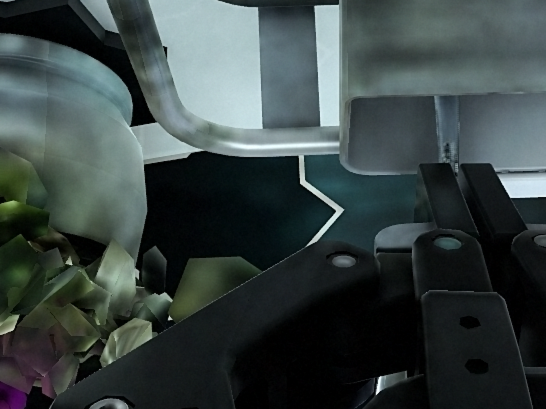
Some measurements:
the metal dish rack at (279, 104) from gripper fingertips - 2.4 inches
